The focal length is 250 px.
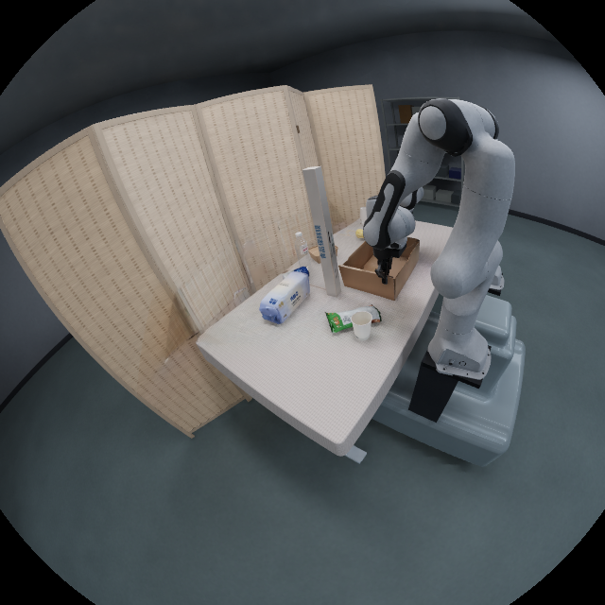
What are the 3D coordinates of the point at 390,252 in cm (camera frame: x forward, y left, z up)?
(84.4, -31.2, 17.5)

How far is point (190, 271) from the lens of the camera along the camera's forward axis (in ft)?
3.518

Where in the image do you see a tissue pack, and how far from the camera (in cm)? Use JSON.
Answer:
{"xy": [269, 306], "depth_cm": 97.5}

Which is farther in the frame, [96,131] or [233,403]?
[233,403]

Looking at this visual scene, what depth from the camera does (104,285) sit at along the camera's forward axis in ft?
2.551

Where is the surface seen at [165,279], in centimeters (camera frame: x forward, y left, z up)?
(93.7, 56.5, 9.6)

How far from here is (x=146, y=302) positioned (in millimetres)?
923

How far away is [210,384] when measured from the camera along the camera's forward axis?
4.296 ft

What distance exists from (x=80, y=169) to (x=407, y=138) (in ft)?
3.351

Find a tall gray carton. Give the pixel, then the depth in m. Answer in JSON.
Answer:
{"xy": [325, 246], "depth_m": 0.930}

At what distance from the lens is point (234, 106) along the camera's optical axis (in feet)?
3.291

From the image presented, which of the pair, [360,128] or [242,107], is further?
[360,128]

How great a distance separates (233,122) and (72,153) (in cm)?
82.3

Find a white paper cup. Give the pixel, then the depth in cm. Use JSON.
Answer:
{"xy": [361, 327], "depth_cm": 80.9}

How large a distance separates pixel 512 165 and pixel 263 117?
1245 mm

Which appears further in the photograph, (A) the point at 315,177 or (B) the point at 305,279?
(B) the point at 305,279

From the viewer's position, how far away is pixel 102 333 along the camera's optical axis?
2.732 feet

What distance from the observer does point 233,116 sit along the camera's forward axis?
103.3 cm

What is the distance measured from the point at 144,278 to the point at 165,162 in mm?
505

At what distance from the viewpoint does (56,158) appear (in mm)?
463
